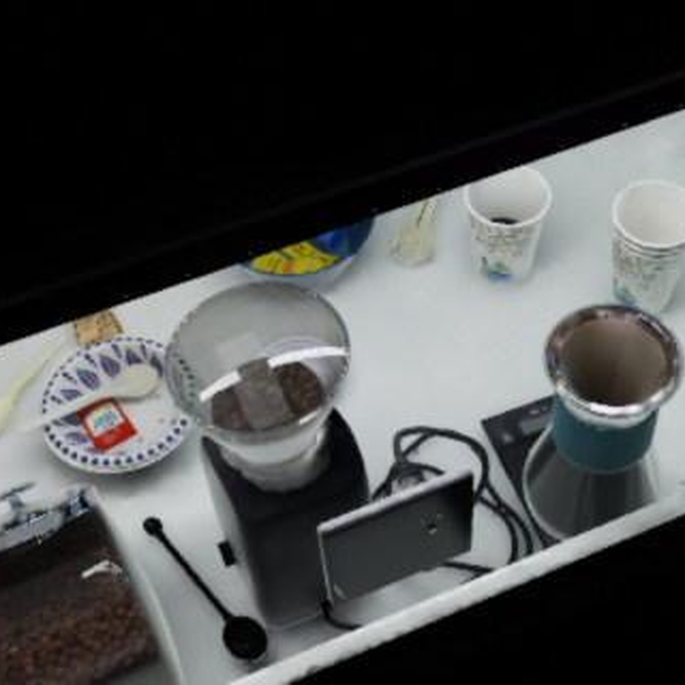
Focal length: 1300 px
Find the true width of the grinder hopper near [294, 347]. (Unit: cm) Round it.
14 cm
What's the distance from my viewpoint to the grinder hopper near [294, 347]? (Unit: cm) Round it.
94 cm
